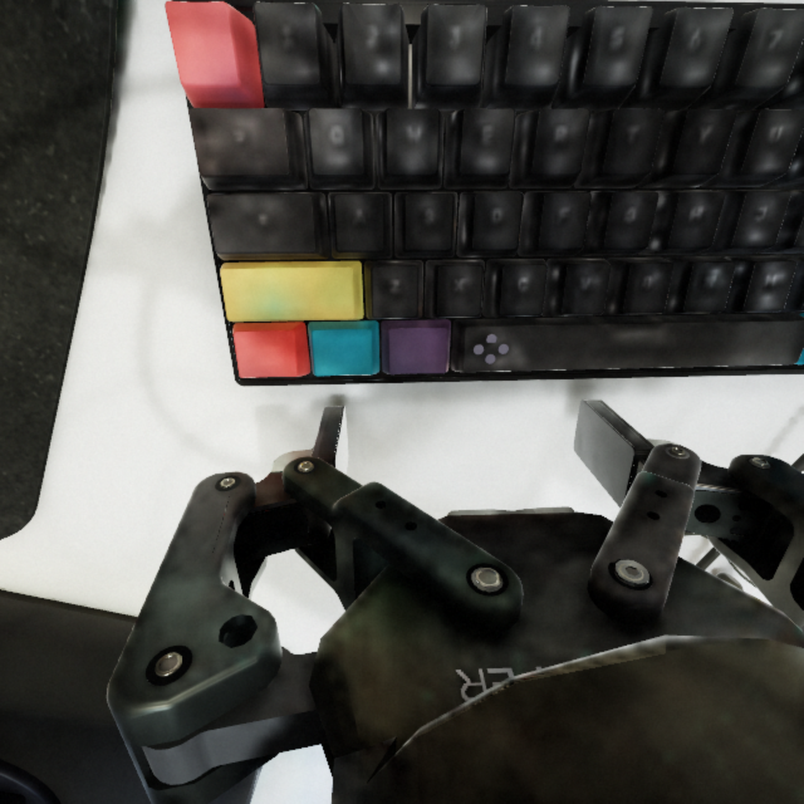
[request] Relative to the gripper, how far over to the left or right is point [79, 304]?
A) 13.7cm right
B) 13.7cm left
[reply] B
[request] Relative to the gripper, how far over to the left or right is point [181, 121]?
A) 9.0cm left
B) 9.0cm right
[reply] A
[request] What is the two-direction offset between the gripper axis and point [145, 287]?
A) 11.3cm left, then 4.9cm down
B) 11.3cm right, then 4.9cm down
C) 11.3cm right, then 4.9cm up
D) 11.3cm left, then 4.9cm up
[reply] D
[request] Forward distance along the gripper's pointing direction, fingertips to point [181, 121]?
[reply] 0.7cm
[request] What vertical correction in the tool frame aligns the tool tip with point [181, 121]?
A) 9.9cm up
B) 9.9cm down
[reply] A
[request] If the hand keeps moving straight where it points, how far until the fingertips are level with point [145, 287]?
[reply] 0.6cm
